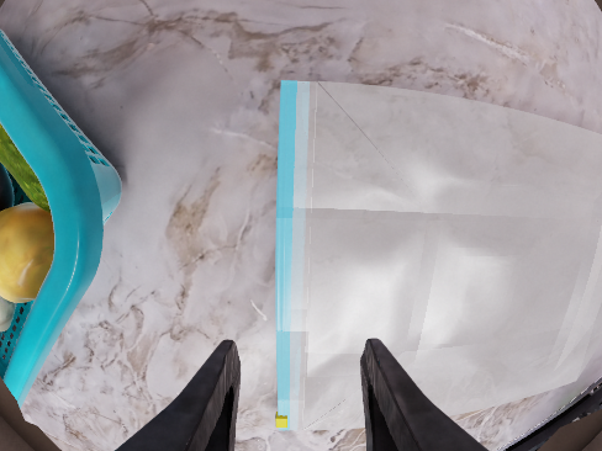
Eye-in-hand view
Depth estimate for the spot at pixel (106,32), please. I need it in centimeters. Roughly is fine. Return JSON. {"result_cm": 16}
Now find how far the spot at pixel (106,32) is from the spot at pixel (117,101). I need it in centimeters. Roughly is fine. Return JSON. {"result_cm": 5}
what is distance of the clear zip top bag at (436,205) to the camera
I need it in centimeters. Roughly is fine. Return JSON. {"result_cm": 17}
What's the depth of the spot at pixel (117,101) in this frame in centimeters? Roughly is fine. Return JSON. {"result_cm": 17}
